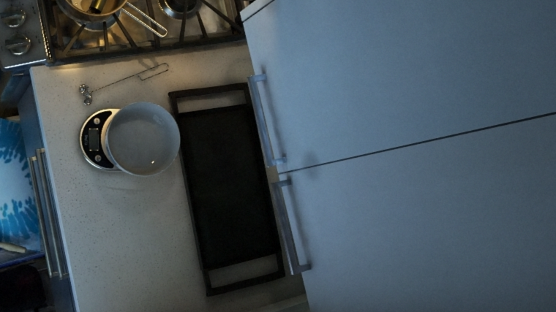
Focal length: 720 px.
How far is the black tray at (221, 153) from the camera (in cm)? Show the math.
Physical size: about 52.2 cm
Opposite edges: (208, 86), (246, 287)
Apparent size = sqrt((246 - 208)^2 + (287 - 86)^2) = 205 px
Distance from the camera = focal length * physical size / apparent size = 720 * 52.2 / 205 = 183.3 cm
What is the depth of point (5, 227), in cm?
219.7
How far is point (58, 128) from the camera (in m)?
1.730
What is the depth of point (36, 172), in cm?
205.3
